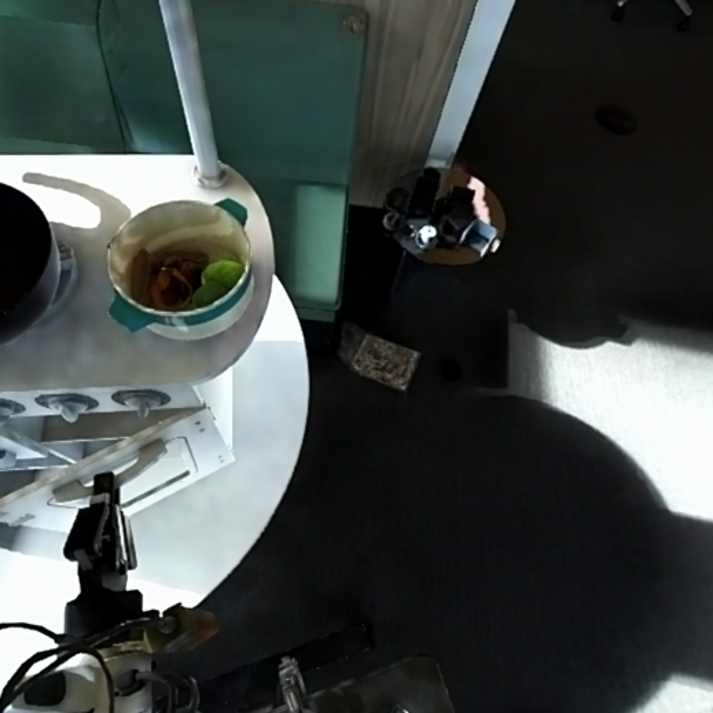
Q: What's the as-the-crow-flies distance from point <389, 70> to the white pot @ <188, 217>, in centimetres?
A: 138.7 centimeters
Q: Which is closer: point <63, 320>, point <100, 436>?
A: point <63, 320>
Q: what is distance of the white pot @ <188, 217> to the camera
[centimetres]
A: 44.5 centimeters
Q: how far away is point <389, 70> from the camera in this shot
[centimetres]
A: 154.5 centimeters
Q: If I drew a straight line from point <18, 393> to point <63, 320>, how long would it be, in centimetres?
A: 8.2 centimeters
